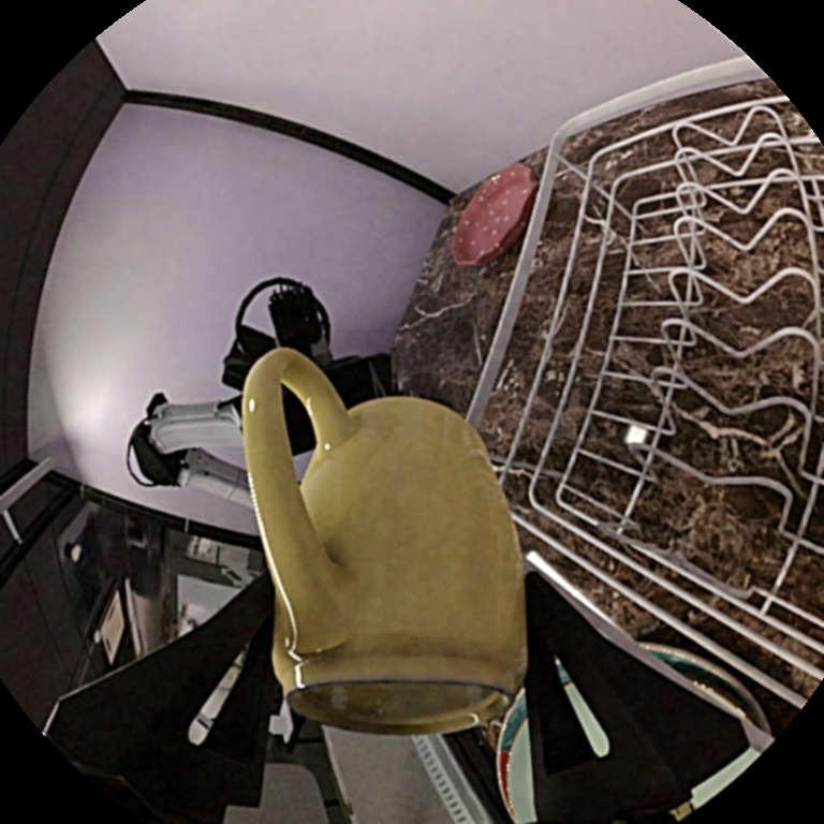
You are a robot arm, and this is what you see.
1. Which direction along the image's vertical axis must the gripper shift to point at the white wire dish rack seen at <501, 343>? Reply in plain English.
Go up.
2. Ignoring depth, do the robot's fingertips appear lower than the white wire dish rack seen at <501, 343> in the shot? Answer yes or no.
Yes.
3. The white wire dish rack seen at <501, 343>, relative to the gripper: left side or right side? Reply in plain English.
Right, no doubt.
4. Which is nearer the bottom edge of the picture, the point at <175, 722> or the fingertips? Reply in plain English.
The point at <175, 722> is closer to the bottom edge than the fingertips.
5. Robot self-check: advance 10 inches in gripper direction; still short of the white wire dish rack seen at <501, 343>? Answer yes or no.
No
